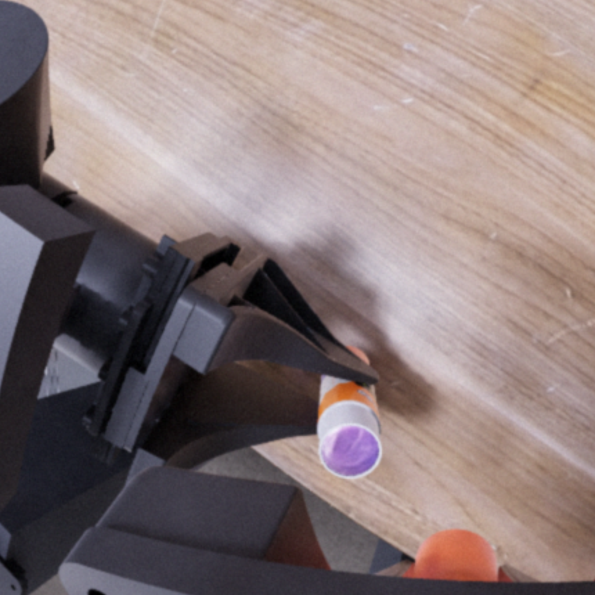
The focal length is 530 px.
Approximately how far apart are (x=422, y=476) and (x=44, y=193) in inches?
9.64

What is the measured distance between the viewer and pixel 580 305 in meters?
0.26

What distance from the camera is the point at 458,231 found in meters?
0.28

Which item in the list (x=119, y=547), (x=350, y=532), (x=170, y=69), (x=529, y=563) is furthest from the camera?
(x=350, y=532)

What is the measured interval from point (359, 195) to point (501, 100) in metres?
0.10

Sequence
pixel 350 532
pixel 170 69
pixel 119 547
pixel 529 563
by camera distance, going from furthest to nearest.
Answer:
1. pixel 350 532
2. pixel 170 69
3. pixel 529 563
4. pixel 119 547

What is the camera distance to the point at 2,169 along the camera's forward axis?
0.477ft

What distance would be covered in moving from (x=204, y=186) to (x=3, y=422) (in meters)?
0.23

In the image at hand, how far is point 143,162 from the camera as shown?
0.34 metres

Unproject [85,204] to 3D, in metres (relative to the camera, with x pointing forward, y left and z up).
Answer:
(0.199, 0.086, 0.037)

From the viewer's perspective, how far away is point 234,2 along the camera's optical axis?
12.66 inches

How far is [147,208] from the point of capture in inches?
13.34

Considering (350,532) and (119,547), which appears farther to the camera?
(350,532)

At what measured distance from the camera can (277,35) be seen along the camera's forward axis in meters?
0.31

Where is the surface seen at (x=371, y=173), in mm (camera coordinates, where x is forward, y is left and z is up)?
(294, -40, 71)

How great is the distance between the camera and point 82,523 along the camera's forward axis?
54.4cm

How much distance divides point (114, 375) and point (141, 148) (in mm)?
223

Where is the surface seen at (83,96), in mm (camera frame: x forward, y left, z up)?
(358, 168, 146)

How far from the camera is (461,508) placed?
282 millimetres

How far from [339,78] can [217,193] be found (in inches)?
3.96

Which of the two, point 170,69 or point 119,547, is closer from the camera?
point 119,547

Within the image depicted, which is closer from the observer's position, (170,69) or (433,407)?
(433,407)

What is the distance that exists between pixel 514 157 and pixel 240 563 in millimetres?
280
